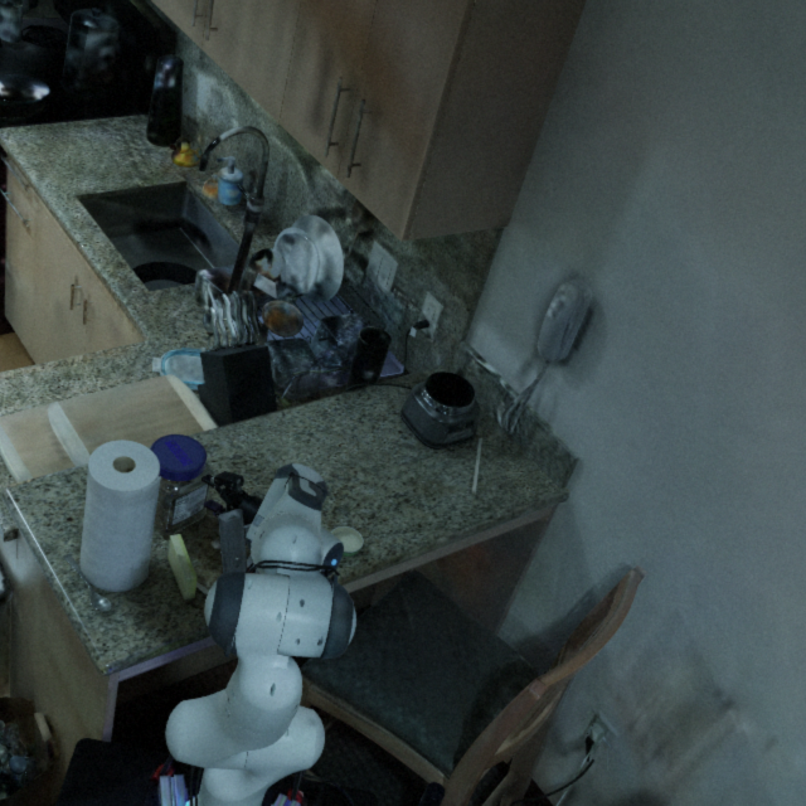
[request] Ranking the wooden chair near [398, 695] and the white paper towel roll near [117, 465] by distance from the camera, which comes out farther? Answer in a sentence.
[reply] For the wooden chair near [398, 695] versus the white paper towel roll near [117, 465], the deeper object is the wooden chair.
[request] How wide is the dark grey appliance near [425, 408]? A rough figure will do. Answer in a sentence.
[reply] The real width of the dark grey appliance near [425, 408] is about 19cm.
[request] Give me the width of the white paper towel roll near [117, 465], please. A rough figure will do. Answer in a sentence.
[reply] From the image, the width of the white paper towel roll near [117, 465] is estimated at 13cm.
